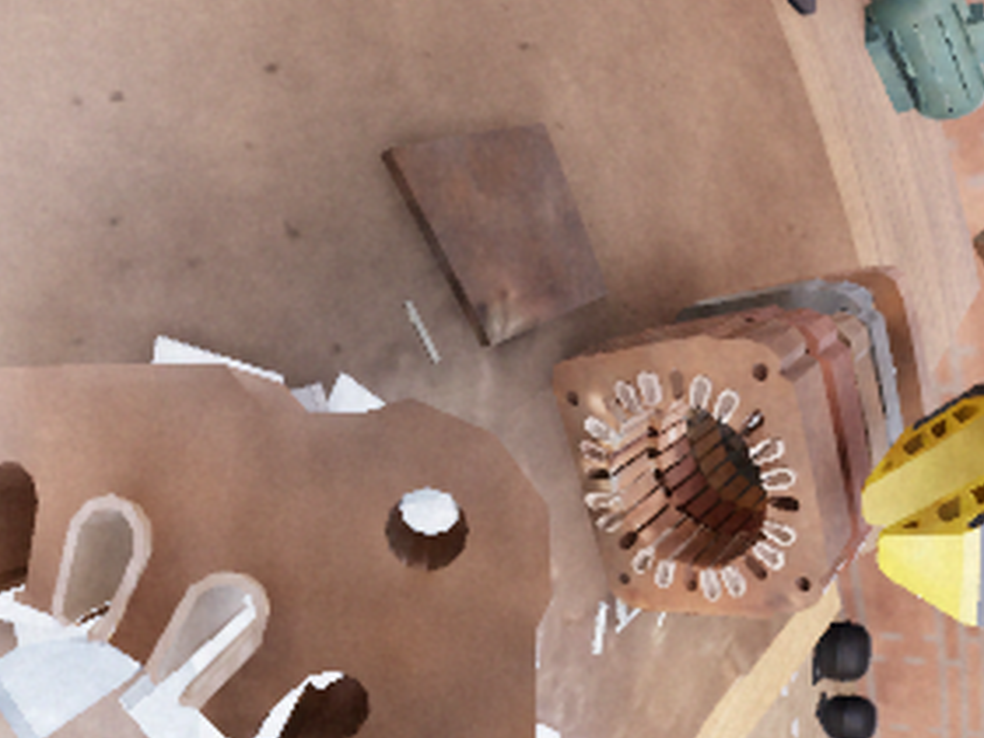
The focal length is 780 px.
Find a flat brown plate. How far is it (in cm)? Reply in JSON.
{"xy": [488, 236], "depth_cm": 30.3}
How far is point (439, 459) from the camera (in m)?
0.065
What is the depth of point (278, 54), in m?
0.248
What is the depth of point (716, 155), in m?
0.462
